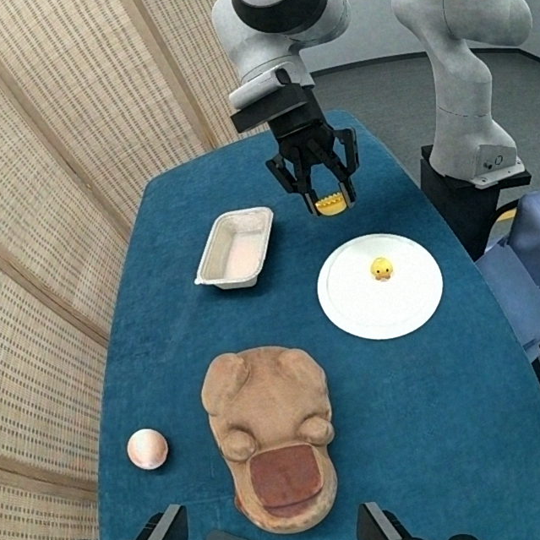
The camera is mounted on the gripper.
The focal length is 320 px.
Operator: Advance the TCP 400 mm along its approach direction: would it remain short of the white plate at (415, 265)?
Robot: Nope.
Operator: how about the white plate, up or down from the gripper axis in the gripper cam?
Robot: Up.
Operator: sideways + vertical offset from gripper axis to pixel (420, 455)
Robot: Right 187 mm / down 56 mm.
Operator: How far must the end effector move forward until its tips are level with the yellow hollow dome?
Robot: 245 mm.
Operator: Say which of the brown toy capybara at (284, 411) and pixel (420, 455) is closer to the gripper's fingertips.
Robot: The brown toy capybara.
